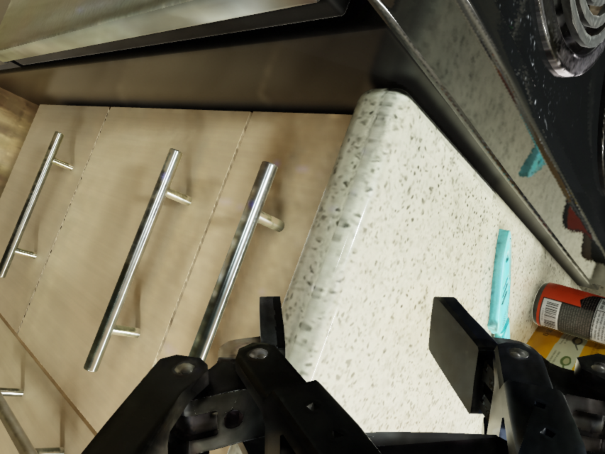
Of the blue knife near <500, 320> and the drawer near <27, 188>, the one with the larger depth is the drawer.
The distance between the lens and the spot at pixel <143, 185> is 48.6 cm.
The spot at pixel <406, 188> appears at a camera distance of 29.5 cm.
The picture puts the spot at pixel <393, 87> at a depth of 28.8 cm.
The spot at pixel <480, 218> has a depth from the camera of 38.5 cm.
